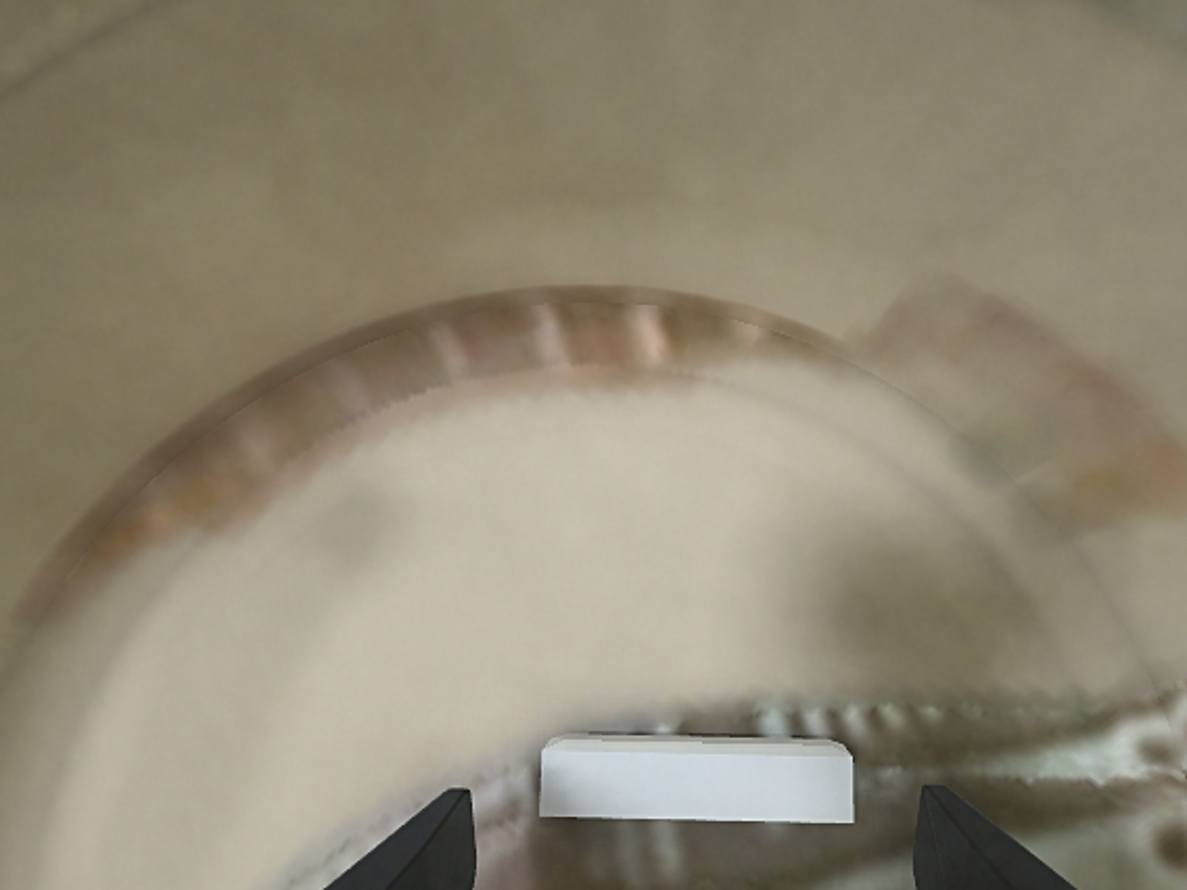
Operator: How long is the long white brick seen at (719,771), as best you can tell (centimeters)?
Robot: approx. 4.9 centimetres
